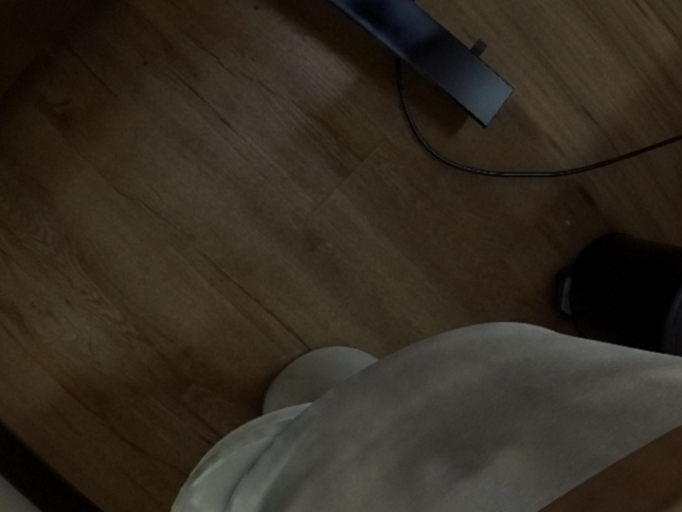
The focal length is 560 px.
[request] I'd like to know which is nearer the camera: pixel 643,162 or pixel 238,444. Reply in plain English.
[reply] Pixel 238,444, by the look of it.
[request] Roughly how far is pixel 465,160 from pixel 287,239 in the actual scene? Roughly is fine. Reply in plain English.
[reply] Somewhere around 31 cm.
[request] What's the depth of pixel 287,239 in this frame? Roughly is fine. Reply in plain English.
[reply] Roughly 86 cm.
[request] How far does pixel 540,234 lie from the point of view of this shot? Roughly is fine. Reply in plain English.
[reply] About 90 cm from the camera.
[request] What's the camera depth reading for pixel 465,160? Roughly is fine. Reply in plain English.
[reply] It's about 87 cm away.
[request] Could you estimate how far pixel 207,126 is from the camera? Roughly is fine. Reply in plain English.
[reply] Estimated at 83 cm.
